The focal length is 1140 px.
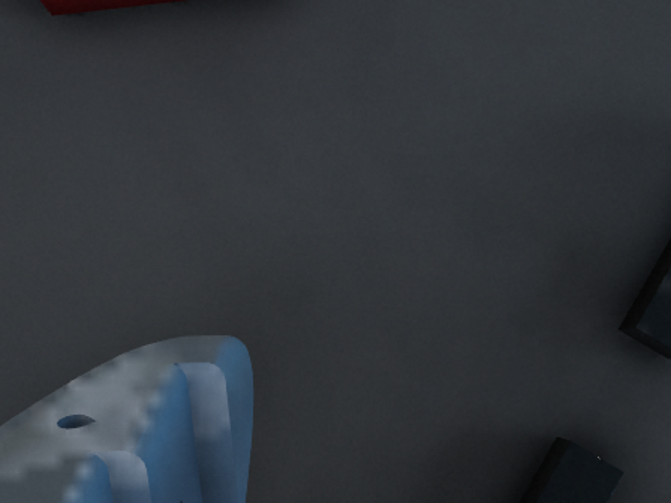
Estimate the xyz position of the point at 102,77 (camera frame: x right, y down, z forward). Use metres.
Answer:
(-0.030, -0.023, 0.151)

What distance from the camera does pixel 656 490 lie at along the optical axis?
0.480ft

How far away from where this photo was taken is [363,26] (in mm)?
152

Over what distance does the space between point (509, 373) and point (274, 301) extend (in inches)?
1.26

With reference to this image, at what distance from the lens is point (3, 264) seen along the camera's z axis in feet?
0.488

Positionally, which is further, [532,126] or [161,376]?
[532,126]

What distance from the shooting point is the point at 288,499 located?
146 mm

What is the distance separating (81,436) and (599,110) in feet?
0.370

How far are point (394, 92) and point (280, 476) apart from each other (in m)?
0.052

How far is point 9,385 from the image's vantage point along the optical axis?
0.147 metres

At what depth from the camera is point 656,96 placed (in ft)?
0.496

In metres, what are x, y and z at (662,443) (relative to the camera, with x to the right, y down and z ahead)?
(0.043, 0.025, 0.147)

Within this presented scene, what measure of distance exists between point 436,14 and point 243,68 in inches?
1.05

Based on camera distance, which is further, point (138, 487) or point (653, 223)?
point (653, 223)

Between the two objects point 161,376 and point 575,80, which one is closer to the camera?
point 161,376

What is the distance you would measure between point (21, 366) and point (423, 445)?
52mm

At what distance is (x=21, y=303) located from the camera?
14.8 centimetres

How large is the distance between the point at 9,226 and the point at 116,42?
0.028 m

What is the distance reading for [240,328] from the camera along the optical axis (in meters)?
0.148

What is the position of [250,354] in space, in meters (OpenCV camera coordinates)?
(-0.011, 0.013, 0.148)

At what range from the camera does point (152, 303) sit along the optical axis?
0.487ft
